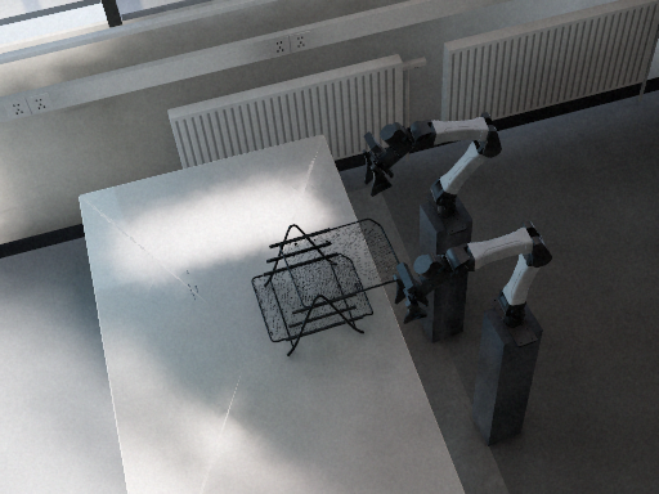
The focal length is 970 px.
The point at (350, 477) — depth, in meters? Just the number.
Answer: 2.86
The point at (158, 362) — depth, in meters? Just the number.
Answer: 3.14
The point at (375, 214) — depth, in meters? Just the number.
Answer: 4.41
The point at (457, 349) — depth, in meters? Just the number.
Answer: 3.96
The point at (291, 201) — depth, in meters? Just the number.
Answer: 3.52
